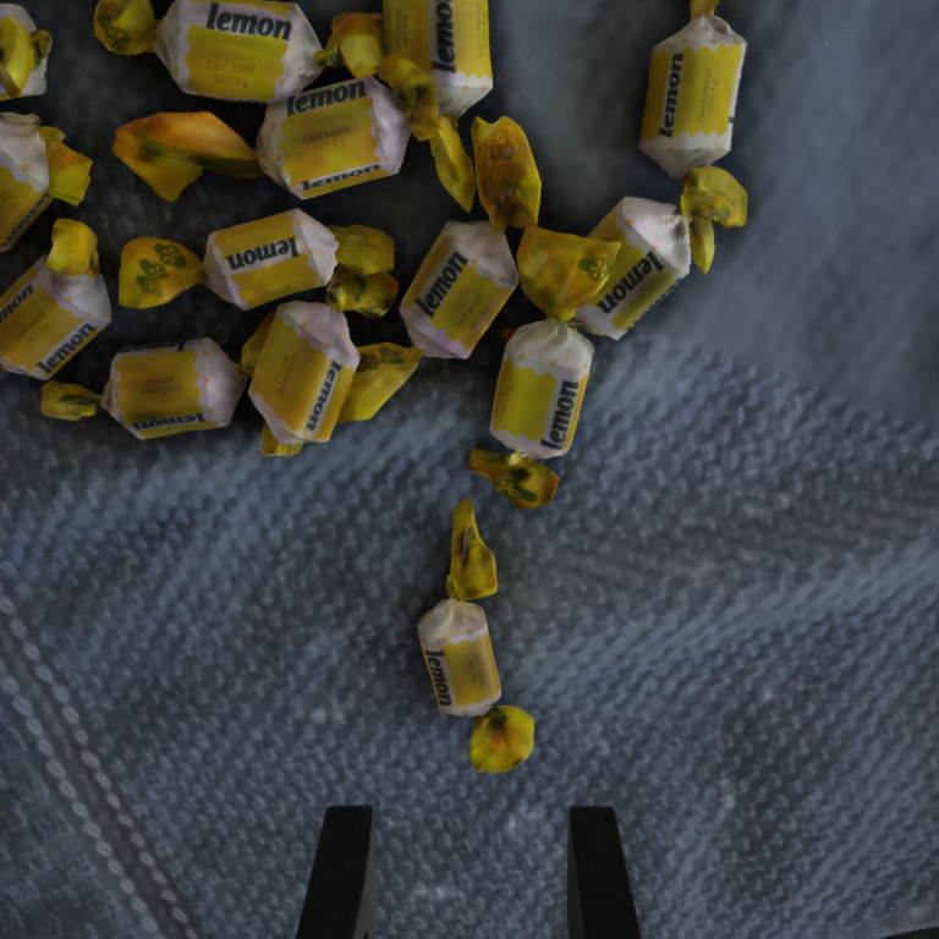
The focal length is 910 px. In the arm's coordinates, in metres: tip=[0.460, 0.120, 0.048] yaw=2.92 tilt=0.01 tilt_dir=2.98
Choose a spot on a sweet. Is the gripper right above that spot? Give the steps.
Sweet: pixel (467, 647)
Where the gripper would land: (468, 712)
Gap right in the image ≈ 0.000 m
Gap up in the image ≈ 0.015 m
Image right, in the arm's axes = (cos(yaw), sin(yaw)) = (cos(2.92), sin(2.92)) = (-0.976, 0.220)
Image up, in the arm's axes = (-sin(yaw), cos(yaw)) = (-0.220, -0.976)
Move = gap right × image right + gap up × image up = 0.000 × (-0.976, 0.220) + 0.015 × (-0.220, -0.976) = (-0.003, -0.015) m
Target = tip + move = (0.460, 0.120) + (-0.003, -0.015) = (0.457, 0.105) m
Length of the move = √((-0.003)² + (-0.015)²) = 0.015 m
Lined up (within 0.02 m)? 0.015 < 0.02, so yes
